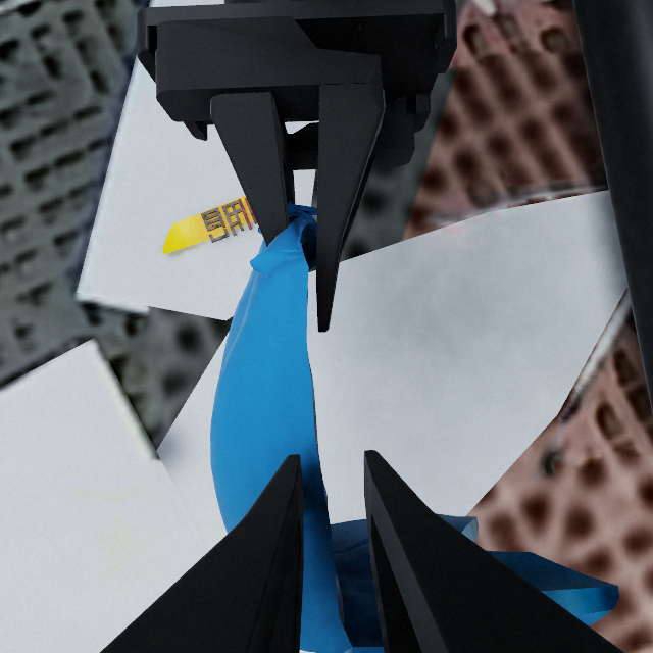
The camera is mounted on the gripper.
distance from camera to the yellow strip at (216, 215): 37.8cm
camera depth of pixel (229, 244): 37.9cm
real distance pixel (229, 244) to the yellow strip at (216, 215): 2.6cm
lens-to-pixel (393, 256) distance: 37.7cm
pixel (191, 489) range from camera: 36.0cm
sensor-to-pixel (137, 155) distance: 38.8cm
